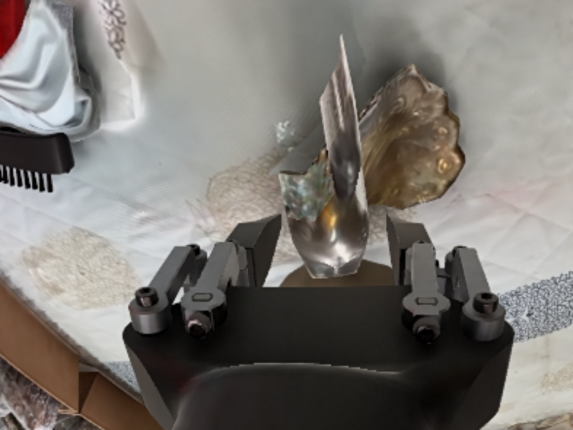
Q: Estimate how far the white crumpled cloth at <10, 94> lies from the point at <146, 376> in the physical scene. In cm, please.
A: 16.3 centimeters
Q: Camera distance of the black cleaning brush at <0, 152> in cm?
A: 22.0 centimeters
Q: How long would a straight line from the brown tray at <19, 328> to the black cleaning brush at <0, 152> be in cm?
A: 22.7 centimeters
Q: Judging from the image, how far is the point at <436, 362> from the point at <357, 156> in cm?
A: 8.1 centimeters
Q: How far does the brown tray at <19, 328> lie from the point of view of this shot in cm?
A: 36.2 centimeters
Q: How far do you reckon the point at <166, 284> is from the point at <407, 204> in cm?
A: 15.9 centimeters
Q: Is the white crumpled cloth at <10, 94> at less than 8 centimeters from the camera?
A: nope
